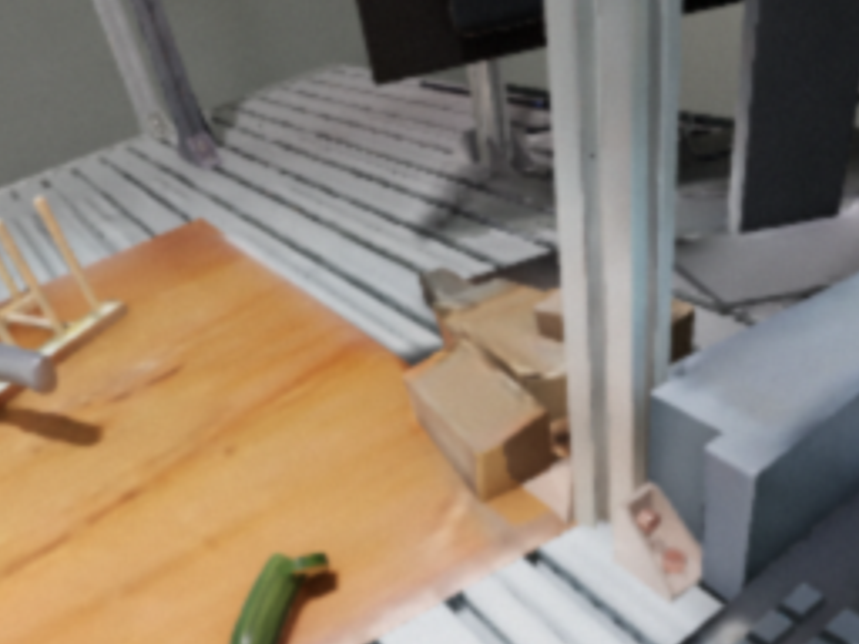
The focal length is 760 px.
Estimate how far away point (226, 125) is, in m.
1.165
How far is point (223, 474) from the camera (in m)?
0.464
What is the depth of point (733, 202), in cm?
54.6
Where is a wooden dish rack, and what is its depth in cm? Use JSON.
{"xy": [58, 347], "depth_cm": 62.3}
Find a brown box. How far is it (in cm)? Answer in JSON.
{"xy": [481, 437], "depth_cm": 38.2}
